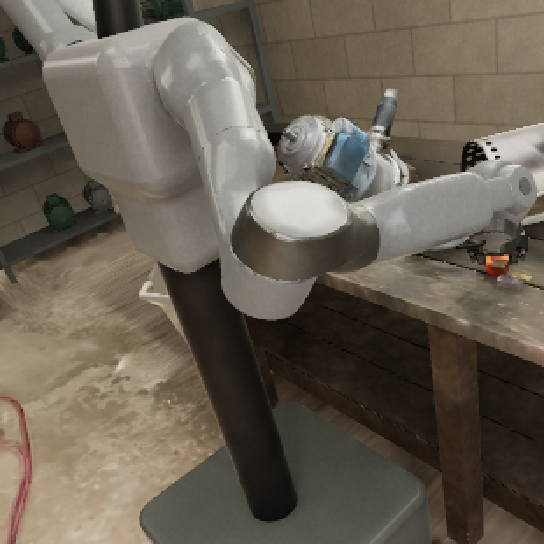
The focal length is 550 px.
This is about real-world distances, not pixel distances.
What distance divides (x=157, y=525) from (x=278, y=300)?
1.14 metres

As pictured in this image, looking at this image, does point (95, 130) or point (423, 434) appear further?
point (423, 434)

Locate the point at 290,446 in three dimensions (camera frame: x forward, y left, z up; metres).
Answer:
(1.544, -0.053, -0.502)

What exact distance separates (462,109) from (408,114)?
29.6cm

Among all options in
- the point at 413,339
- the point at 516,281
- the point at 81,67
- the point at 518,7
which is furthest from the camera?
the point at 518,7

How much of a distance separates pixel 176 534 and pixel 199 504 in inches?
3.86

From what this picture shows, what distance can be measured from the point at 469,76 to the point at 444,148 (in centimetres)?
87.3

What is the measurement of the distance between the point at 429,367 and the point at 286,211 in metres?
1.35

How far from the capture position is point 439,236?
59.5 cm

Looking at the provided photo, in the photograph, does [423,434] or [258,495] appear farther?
[423,434]

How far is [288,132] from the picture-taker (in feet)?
3.64

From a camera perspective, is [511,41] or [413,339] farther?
[511,41]

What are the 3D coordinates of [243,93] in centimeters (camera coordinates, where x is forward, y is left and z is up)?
(66.6, 3.4, 21.0)

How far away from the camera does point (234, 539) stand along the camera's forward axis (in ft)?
4.30

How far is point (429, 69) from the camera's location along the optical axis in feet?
8.04

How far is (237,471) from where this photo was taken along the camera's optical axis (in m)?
1.28

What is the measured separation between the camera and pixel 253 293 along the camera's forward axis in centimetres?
50.6

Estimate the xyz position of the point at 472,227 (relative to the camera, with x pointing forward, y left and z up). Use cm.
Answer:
(62.7, -22.7, 5.0)

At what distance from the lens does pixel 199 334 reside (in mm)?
1072

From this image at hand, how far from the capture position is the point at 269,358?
2011mm

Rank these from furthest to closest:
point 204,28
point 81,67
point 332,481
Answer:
point 332,481, point 81,67, point 204,28

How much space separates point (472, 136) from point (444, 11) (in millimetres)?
510

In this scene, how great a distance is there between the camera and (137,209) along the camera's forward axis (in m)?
0.95
